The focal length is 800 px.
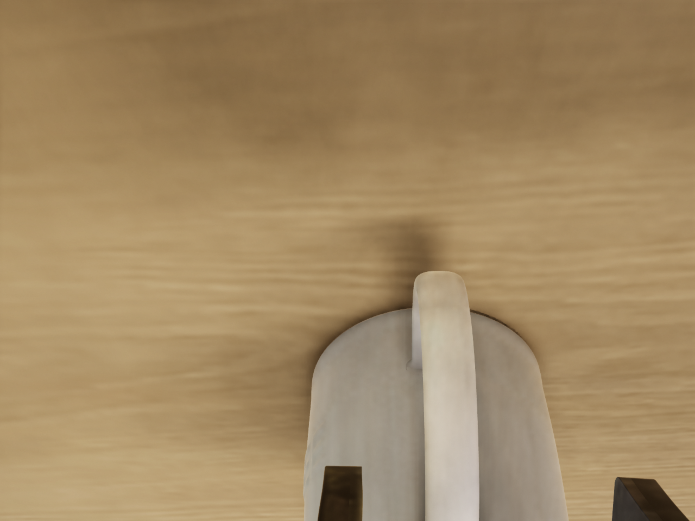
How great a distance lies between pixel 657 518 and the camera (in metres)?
0.140

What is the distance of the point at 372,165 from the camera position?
24.9cm

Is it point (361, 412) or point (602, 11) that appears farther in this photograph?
point (361, 412)

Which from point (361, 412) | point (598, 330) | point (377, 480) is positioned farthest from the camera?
point (598, 330)

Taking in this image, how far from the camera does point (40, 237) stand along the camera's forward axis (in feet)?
0.887

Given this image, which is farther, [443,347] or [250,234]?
[250,234]

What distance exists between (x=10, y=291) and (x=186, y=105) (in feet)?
0.347

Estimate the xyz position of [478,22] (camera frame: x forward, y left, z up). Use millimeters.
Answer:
(218, -35, 65)

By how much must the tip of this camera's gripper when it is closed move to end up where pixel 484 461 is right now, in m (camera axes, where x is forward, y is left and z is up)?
(0.076, -0.013, -0.009)

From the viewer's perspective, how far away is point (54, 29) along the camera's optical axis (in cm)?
22.1

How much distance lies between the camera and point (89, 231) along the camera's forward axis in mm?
268

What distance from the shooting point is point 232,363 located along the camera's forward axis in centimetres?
31.0

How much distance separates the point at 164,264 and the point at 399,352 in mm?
86

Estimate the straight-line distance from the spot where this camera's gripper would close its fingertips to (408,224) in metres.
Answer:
0.118

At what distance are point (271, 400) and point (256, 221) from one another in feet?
0.302

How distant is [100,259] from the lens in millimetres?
276

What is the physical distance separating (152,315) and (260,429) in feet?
0.247

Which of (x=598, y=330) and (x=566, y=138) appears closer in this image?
(x=566, y=138)

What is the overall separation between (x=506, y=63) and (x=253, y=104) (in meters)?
0.074

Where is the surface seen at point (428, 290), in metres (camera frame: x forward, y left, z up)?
(0.235, -0.024, -0.009)

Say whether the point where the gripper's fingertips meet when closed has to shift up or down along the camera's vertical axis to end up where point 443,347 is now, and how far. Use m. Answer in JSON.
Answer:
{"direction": "up", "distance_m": 0.027}

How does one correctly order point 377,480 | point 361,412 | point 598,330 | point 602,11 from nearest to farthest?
point 602,11
point 377,480
point 361,412
point 598,330

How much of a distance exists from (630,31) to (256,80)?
105 millimetres

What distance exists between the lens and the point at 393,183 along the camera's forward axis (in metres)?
0.253

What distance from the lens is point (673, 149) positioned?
0.243 m

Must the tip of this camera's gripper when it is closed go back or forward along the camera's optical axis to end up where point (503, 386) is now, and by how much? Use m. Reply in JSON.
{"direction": "forward", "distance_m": 0.101}

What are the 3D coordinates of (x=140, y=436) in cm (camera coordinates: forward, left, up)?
(34.2, 8.8, -7.5)
